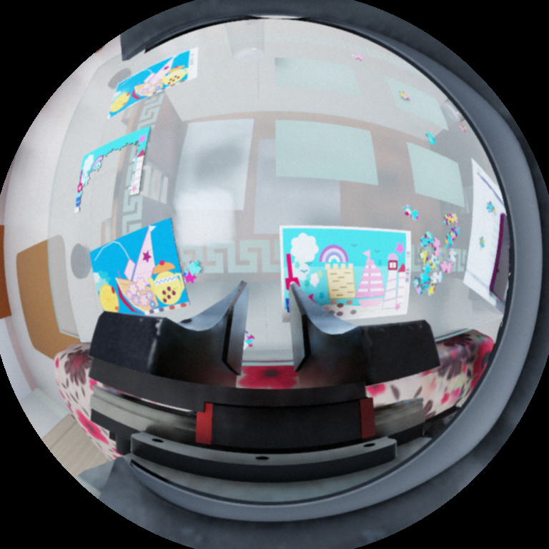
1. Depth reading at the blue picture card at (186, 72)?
16.2 cm.
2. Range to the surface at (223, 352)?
8.1 cm.
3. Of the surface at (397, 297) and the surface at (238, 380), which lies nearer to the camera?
The surface at (397, 297).
